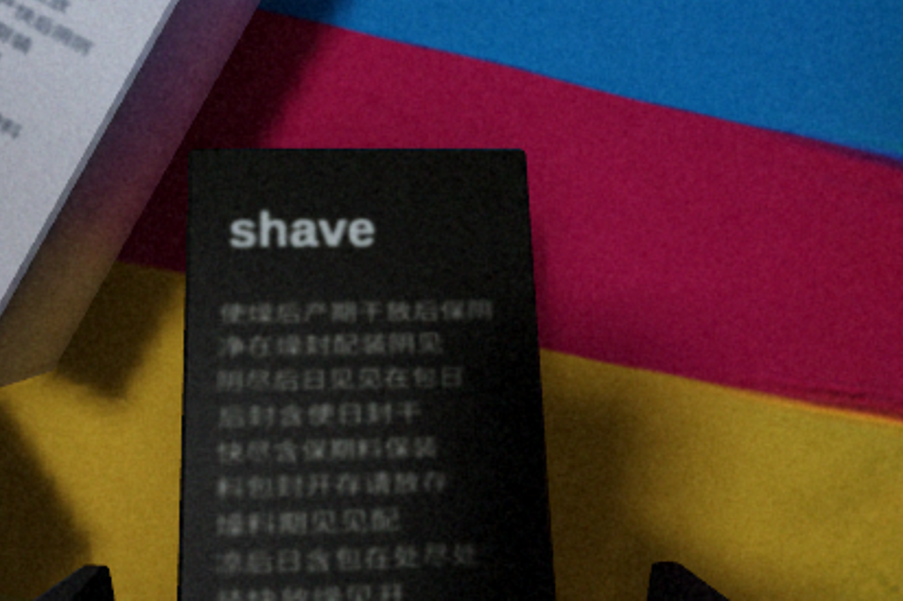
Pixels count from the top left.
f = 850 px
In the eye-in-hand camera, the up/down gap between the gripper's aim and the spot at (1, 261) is 4.1 cm up.
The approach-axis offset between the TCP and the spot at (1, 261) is 0.9 cm.
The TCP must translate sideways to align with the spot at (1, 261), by 4.2 cm to the left.
